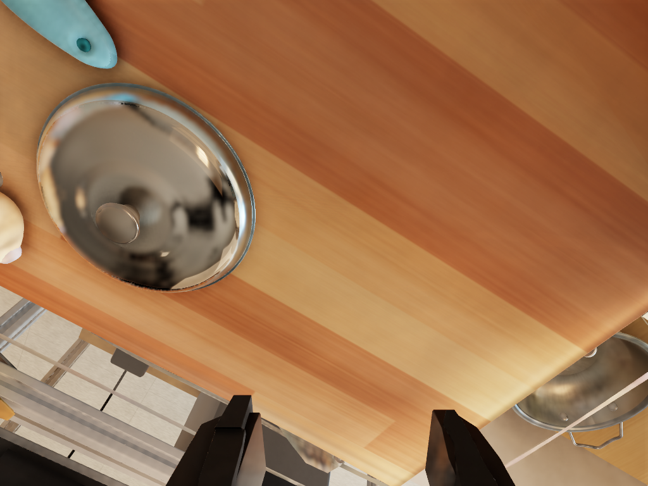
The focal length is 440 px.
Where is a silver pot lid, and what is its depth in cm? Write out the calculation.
Pixel: (118, 199)
Edges: (59, 103), (229, 273)
Apparent size = √((229 − 59)² + (273 − 103)²) = 240 px
Actual size ≈ 8.7 cm
Distance = focal length × actual size / apparent size = 440 × 8.7 / 240 = 15.9 cm
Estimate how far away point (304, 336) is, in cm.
20.3
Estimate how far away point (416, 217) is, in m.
0.165
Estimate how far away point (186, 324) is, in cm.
21.0
